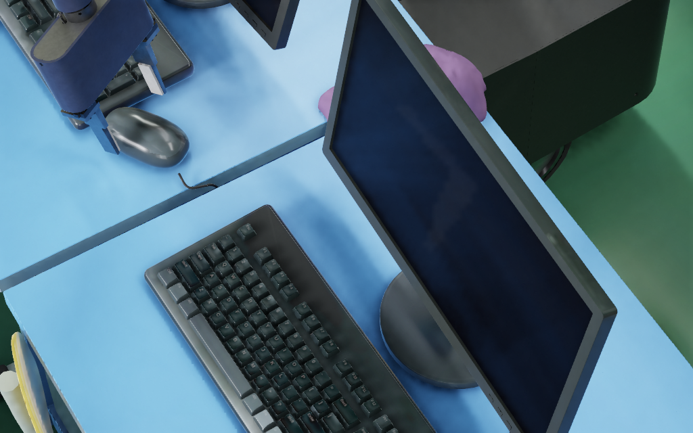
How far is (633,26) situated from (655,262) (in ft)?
1.307

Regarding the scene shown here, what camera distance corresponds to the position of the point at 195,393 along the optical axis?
85.98 inches

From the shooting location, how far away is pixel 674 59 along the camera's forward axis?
3.402m

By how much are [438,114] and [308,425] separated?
0.369m

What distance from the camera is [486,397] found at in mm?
2174

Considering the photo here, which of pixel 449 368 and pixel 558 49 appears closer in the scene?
pixel 449 368

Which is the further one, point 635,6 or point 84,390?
point 635,6

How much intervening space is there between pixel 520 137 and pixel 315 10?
648mm

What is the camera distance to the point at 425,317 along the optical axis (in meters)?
2.215

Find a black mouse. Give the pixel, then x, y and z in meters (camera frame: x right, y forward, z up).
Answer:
[140, 128], at (-0.240, 2.347, 0.102)

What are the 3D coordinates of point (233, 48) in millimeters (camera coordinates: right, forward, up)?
(-138, 2458, 205)

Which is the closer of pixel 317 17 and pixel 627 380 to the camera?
pixel 627 380

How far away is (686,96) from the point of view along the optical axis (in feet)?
11.014

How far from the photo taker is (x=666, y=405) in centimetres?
216.4

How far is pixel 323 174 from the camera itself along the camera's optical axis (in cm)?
234.6

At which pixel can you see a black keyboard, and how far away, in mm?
(287, 360), 2176 mm

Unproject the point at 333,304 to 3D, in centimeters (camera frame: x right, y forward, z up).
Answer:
(-1.4, 221.4, -9.7)

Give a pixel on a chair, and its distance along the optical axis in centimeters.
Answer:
(25, 411), 228.5 centimeters

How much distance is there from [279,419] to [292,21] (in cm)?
48.0

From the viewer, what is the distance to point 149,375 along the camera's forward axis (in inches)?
86.52

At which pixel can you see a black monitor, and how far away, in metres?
[475,295], 2.054 metres
